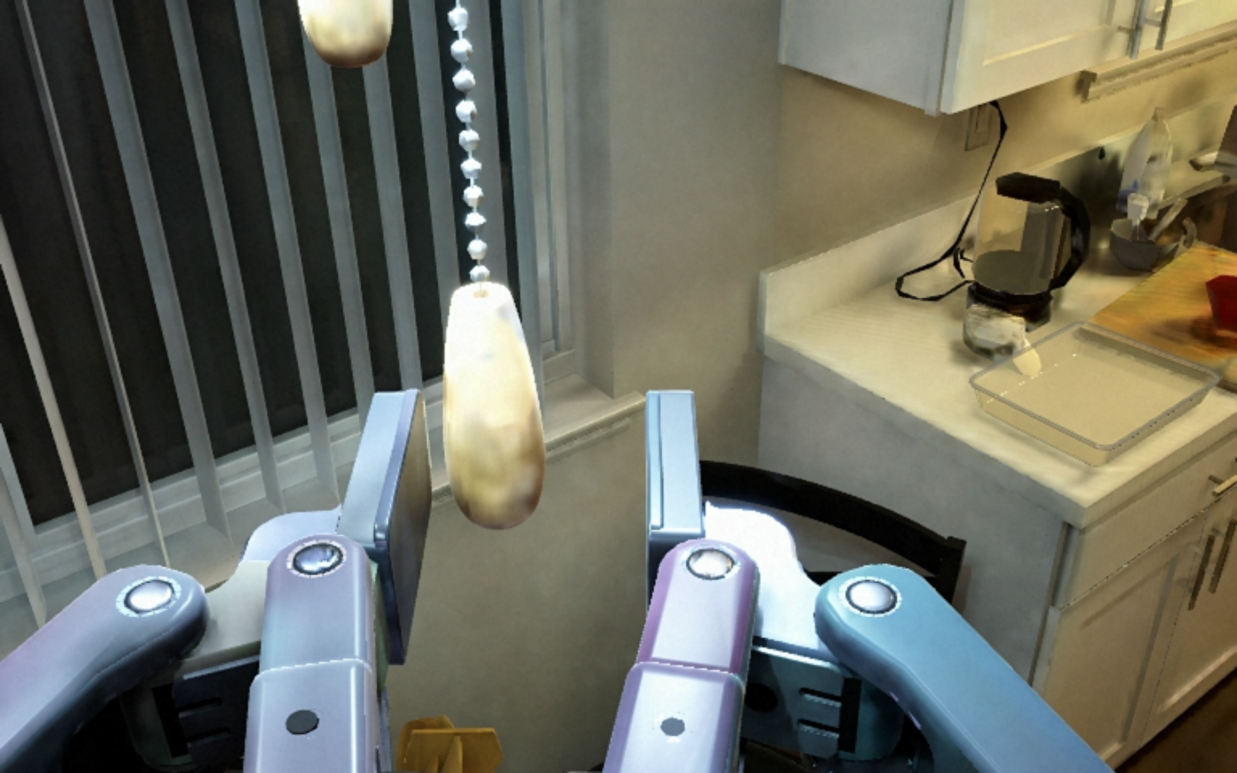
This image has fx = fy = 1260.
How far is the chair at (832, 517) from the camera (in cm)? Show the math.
Real size ≈ 39.9 cm
Endpoints: (704, 460), (959, 573)
Size in the image = √((959 - 704)² + (573 - 460)²) = 279 px
Depth = focal length · real size / size in the image = 1260 · 39.9 / 279 = 180.2 cm
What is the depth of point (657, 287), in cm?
195.3
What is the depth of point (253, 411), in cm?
167.2
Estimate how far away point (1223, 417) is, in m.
1.903
